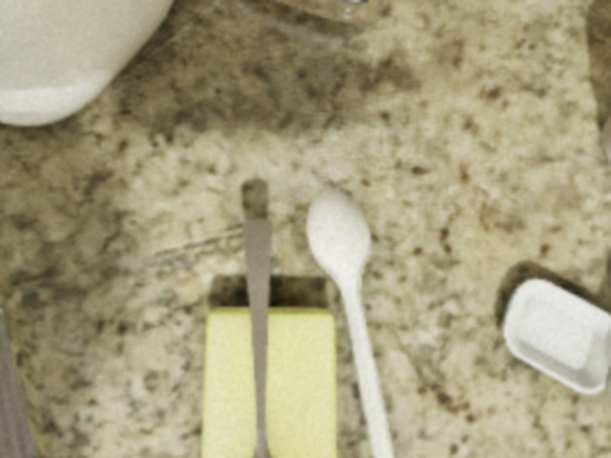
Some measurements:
Camera-to-yellow sponge at pixel (300, 356) range? A rough figure will do.
I'd say 28 centimeters.
How far into the scene is the white spoon at pixel (337, 214), counting from the camera? A rough figure will do.
The white spoon at pixel (337, 214) sits about 30 centimeters away.
How far is the yellow sponge at pixel (300, 356) away from the white spoon at pixel (337, 214)? A rough figure will do.
I get 8 centimeters.
The spot at (497, 383) — depth? A rough figure will do.
I'd estimate 31 centimeters.
Depth of the spot at (53, 149) from the viewer? A rough figure will do.
That's 29 centimeters.
Please verify whether the lens is less than 52 centimeters from the spot at (497, 81). (Y/N)
Y.
Quick one: depth of the spot at (268, 447)? A rough figure will do.
About 28 centimeters from the camera.
How far does the spot at (122, 246) lie from the point of view of this shot? A rough figure will do.
29 centimeters from the camera.
